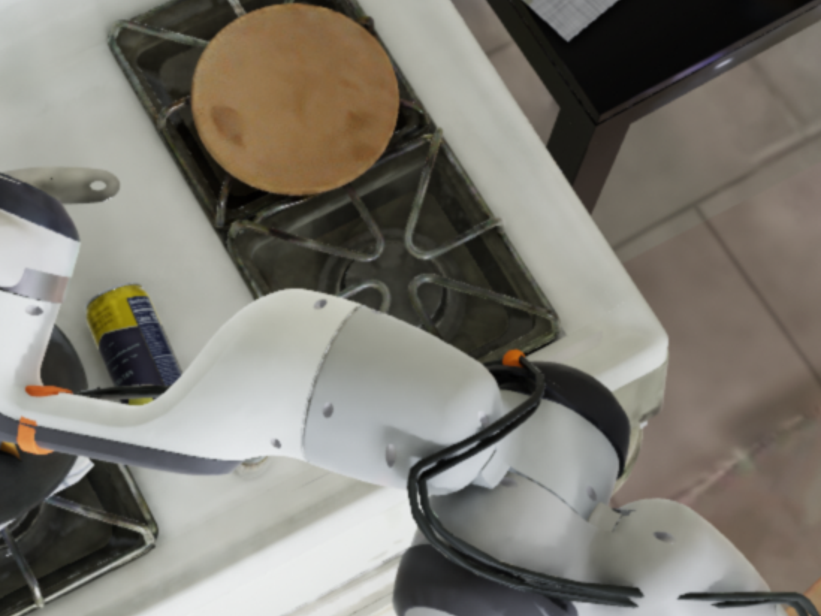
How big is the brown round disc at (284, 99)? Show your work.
Actual span ≈ 18.1 cm
Edge pixels: (191, 99), (399, 99)
Apparent span = 399 − 191 = 208 px
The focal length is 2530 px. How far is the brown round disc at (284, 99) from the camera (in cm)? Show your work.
Distance = focal length × actual span ÷ apparent span = 2530 × 18.1 ÷ 208 = 220.2 cm
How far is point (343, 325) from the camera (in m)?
1.644
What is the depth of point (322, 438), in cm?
163.1
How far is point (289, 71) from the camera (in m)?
2.217
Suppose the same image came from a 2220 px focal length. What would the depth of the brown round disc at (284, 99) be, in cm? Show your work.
Distance = focal length × actual span ÷ apparent span = 2220 × 18.1 ÷ 208 = 193.2 cm
